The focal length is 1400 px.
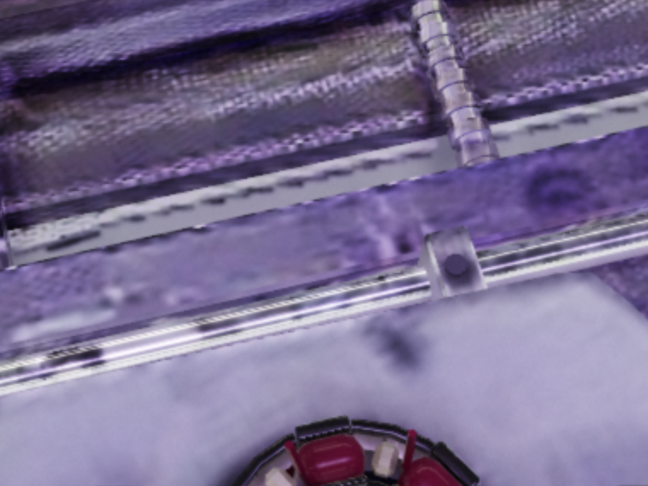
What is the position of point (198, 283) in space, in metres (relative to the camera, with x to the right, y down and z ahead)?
(-0.026, 0.008, 0.286)

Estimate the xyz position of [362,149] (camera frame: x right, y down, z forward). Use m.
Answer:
(0.014, -0.035, 0.528)

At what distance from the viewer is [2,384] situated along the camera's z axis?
0.249m

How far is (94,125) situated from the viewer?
514mm

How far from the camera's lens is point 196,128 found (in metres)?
0.515

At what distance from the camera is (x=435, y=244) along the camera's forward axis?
0.255 meters

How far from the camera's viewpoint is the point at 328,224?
29.2 cm

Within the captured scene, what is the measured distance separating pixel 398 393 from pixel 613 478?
0.022 metres

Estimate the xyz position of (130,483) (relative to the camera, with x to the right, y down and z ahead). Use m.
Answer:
(-0.019, 0.023, 0.133)

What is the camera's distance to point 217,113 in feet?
1.700

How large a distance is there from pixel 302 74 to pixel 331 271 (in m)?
0.249

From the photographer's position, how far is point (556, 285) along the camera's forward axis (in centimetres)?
14.4

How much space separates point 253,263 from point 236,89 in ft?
0.799

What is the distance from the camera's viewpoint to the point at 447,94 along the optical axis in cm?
49.8

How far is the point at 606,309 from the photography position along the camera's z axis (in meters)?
0.143

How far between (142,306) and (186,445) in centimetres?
15.0
